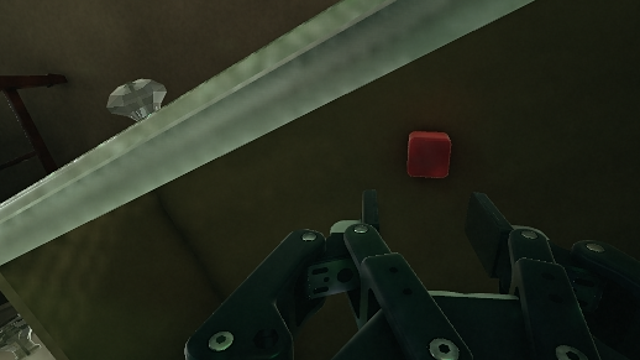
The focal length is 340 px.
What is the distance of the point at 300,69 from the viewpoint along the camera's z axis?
11.6cm

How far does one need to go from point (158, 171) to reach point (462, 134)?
18.6 cm

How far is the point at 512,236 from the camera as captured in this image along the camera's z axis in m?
0.117

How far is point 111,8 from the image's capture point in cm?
93.4

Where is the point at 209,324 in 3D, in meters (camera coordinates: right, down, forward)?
(-0.026, 0.034, 0.082)

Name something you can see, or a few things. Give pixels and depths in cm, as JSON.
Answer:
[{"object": "red cube", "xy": [421, 154], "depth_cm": 21.4}]

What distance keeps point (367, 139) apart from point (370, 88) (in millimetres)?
35

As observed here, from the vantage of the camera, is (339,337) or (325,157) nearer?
(325,157)

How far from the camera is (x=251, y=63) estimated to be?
0.111m

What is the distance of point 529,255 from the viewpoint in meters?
0.105

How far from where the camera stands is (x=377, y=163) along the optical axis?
0.821ft

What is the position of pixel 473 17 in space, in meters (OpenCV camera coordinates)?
(0.045, -0.047, 0.098)

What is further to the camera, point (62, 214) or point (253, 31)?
point (253, 31)

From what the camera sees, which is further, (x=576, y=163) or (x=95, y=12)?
(x=95, y=12)

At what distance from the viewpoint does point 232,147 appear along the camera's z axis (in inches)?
5.22

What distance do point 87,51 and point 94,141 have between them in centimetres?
26.4

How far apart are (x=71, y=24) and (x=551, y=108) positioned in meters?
1.193

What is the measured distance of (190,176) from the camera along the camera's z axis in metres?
0.294
